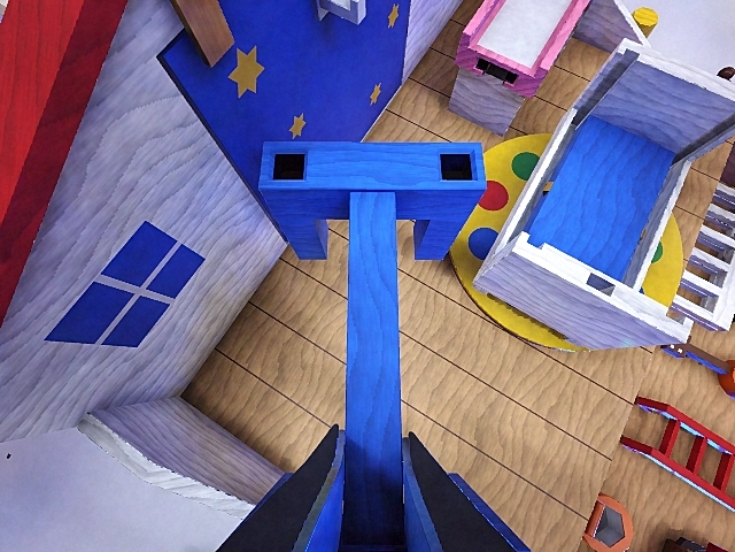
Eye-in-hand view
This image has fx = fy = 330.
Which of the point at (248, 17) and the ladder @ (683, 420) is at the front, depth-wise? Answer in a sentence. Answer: The point at (248, 17) is the nearer one.
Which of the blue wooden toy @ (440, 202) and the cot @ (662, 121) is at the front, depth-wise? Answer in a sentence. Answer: The blue wooden toy is the nearer one.
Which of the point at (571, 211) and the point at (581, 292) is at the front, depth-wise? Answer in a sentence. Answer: The point at (581, 292) is the nearer one.
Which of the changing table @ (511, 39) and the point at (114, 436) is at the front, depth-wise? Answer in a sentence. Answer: The point at (114, 436) is the nearer one.
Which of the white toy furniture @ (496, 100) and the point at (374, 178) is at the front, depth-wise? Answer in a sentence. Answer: The point at (374, 178) is the nearer one.
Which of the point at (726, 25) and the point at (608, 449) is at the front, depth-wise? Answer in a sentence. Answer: The point at (608, 449) is the nearer one.
